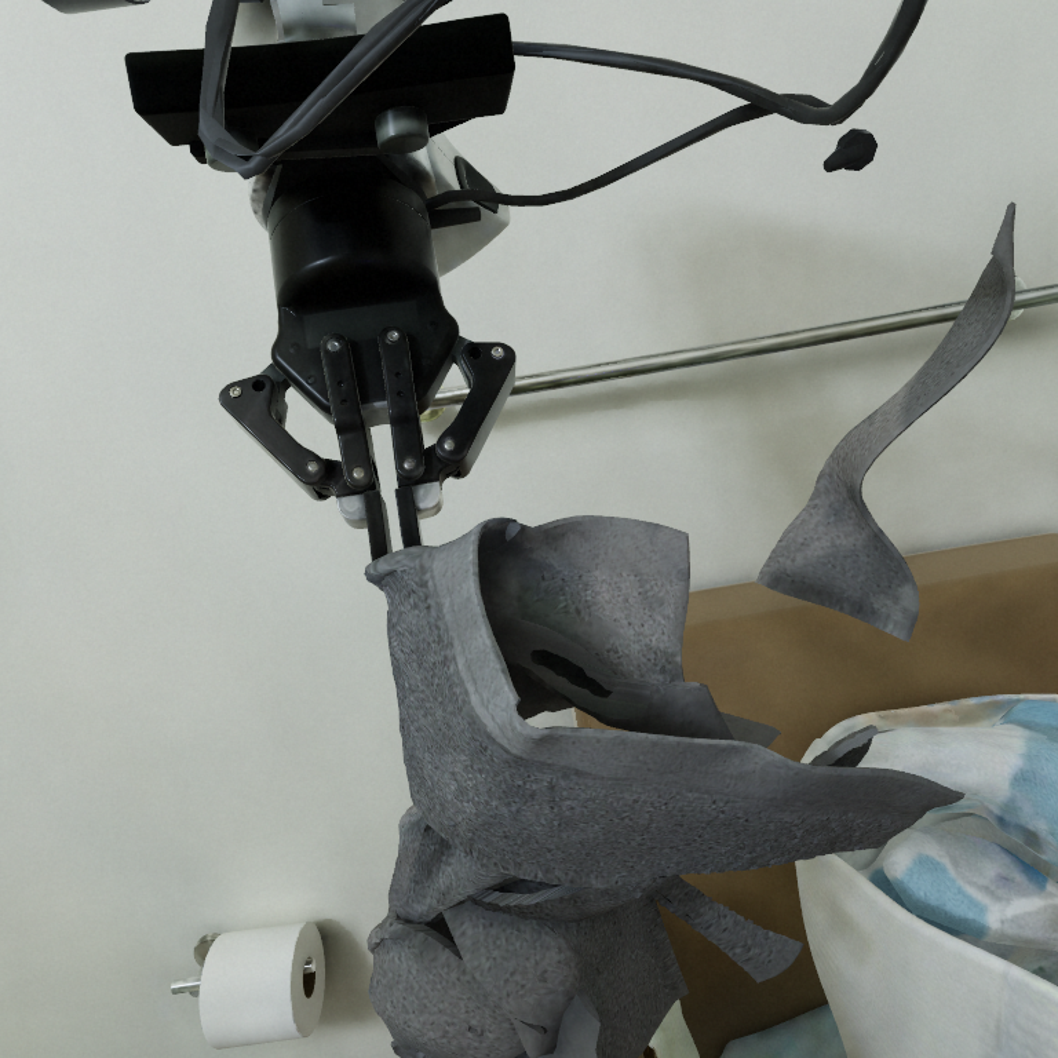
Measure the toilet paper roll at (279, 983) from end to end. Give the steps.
True span ≈ 14.9 cm
Edge pixels: (200, 994), (324, 977)
Apparent span = √((324 - 200)² + (994 - 977)²) = 125 px
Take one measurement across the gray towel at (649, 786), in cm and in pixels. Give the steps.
True span ≈ 21.3 cm
Edge pixels: (409, 788), (940, 784)
Apparent span = √((940 - 409)² + (788 - 784)²) = 531 px
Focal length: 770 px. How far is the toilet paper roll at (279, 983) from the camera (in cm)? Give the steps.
Distance from the camera = focal length · true span / apparent span = 770 · 14.9 / 125 = 91.8 cm
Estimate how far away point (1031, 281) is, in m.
0.81
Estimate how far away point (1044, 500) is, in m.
0.86
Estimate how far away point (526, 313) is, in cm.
80.0
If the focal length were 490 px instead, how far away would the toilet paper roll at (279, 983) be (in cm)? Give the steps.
Distance from the camera = focal length · true span / apparent span = 490 · 14.9 / 125 = 58.4 cm
